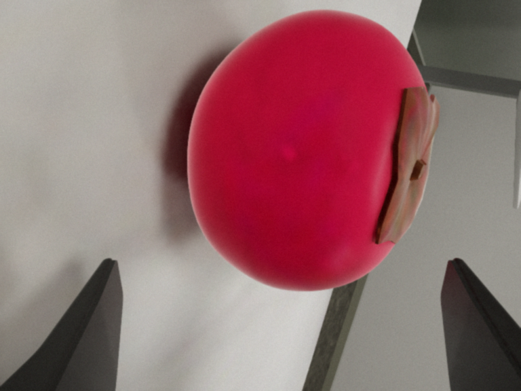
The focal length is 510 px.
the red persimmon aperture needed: 66 mm.
